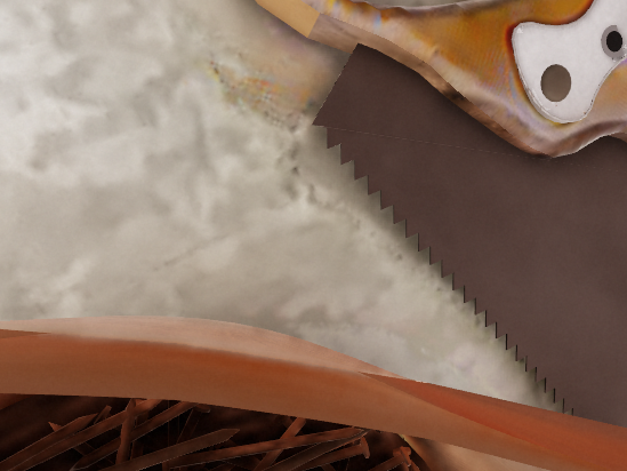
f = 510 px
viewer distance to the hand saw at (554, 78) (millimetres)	156
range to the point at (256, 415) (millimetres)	133
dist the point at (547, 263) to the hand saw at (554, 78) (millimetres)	62
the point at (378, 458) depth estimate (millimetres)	140
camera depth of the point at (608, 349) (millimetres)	183
